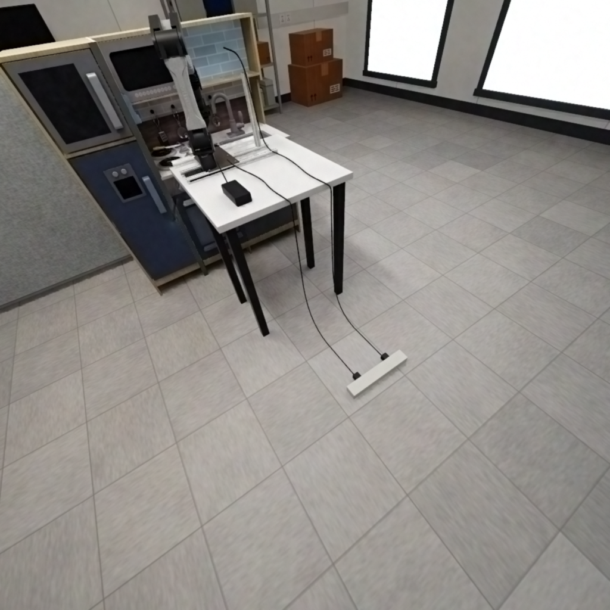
Work out how far the blue fridge door at (119, 182) is from the camera's viewpoint. Reply in plain English. Answer: Looks like 121.4 centimeters.
Compute the depth of the cabinet door at (67, 86) in camera coordinates. Reply in plain English. Answer: 93.3 centimeters from the camera.
Range to the surface at (94, 98)? Reply in plain English. Answer: I'd say 98.5 centimeters.
Depth-wise, which is further back, the surface at (83, 118) or the surface at (500, 575)? Reply in plain English. Answer: The surface at (83, 118) is farther.
